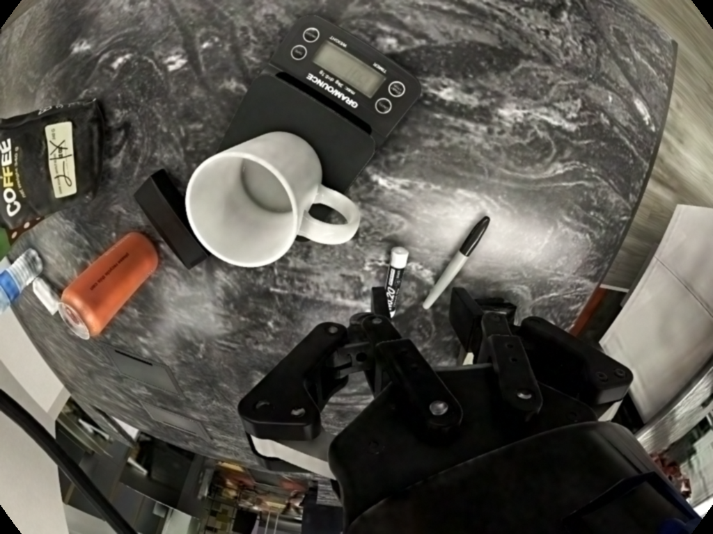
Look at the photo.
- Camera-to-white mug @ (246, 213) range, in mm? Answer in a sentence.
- Relative to the camera, the white mug @ (246, 213) sits at a depth of 245 millimetres.
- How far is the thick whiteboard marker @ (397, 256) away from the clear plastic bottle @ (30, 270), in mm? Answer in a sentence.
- Between the thick whiteboard marker @ (397, 256) and the clear plastic bottle @ (30, 270), the distance is 730 millimetres.
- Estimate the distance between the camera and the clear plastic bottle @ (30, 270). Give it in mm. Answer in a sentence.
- From where the picture was taken, the clear plastic bottle @ (30, 270) is about 347 millimetres away.
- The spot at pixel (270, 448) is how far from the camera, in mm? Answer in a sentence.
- The spot at pixel (270, 448) lies at roughly 73 millimetres from the camera.
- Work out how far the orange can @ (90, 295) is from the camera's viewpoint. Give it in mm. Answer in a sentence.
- The camera is separated from the orange can @ (90, 295) by 225 millimetres.
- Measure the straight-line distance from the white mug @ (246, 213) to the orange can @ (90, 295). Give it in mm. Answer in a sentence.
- The estimated distance from the orange can @ (90, 295) to the white mug @ (246, 213) is 206 millimetres.
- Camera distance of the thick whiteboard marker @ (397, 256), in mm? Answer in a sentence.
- The thick whiteboard marker @ (397, 256) has a depth from the camera of 310 millimetres.
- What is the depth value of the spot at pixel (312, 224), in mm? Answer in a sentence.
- In camera coordinates, the spot at pixel (312, 224) has a depth of 189 millimetres.
